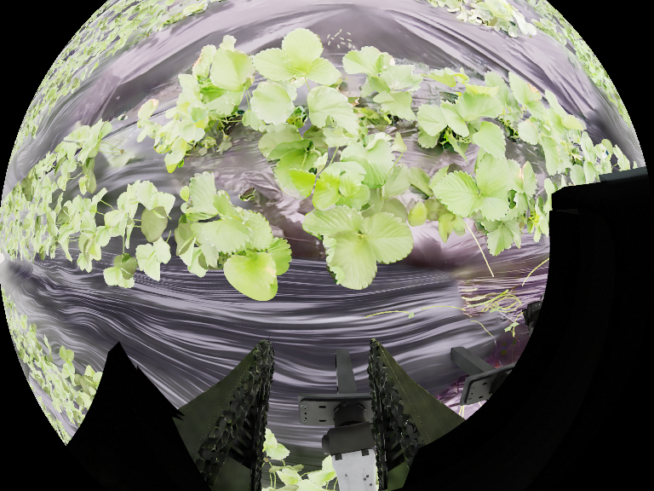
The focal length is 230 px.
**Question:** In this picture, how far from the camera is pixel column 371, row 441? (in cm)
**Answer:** Roughly 24 cm from the viewpoint.

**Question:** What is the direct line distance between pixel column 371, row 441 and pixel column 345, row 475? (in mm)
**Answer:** roughly 67 mm

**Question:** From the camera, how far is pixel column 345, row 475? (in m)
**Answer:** Around 0.19 m.

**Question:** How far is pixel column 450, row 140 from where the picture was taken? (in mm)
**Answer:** It's about 317 mm away.

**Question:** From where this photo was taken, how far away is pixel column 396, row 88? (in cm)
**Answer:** Its depth is about 32 cm.

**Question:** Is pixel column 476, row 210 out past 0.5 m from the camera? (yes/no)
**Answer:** no

